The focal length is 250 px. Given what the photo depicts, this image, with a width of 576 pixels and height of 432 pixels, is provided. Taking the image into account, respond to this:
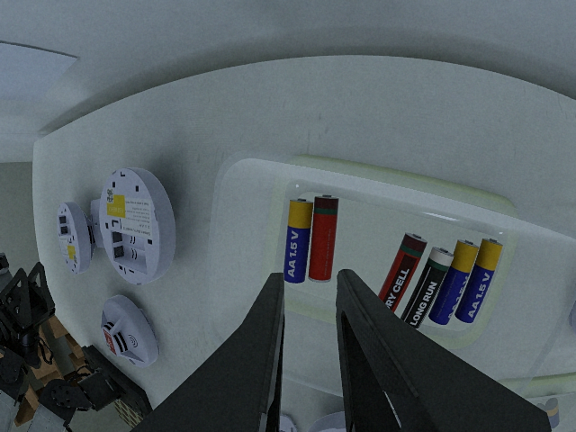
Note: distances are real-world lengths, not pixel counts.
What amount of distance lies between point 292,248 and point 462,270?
0.098m

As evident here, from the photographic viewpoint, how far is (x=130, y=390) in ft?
0.901

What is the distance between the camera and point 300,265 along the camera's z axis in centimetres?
14.3

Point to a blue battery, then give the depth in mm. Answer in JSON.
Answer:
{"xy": [297, 260], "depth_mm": 142}

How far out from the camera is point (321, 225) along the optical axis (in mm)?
134

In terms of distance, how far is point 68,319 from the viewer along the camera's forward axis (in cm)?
39.7

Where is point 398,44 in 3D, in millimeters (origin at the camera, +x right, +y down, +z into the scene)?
(86, -134, 149)

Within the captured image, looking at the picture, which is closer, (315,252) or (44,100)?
(315,252)

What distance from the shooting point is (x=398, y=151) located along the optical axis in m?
0.132

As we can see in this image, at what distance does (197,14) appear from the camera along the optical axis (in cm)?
12.7

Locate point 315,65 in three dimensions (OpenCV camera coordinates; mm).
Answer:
(18, -99, 141)

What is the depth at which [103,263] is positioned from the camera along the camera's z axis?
262 mm

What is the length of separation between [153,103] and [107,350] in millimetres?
418

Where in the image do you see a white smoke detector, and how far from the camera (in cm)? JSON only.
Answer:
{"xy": [143, 205], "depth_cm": 15.7}

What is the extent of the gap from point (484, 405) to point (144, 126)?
0.275 m

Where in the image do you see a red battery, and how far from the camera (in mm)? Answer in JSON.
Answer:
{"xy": [324, 250], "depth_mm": 136}

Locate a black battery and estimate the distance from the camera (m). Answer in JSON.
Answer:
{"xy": [437, 264], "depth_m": 0.114}

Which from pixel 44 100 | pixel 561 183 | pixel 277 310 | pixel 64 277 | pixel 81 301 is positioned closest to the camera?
pixel 277 310

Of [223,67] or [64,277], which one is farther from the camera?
[64,277]

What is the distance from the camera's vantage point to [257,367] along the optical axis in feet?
0.129

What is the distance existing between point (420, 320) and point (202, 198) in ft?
0.570

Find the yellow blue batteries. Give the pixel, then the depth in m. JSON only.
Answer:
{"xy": [445, 299], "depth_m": 0.114}
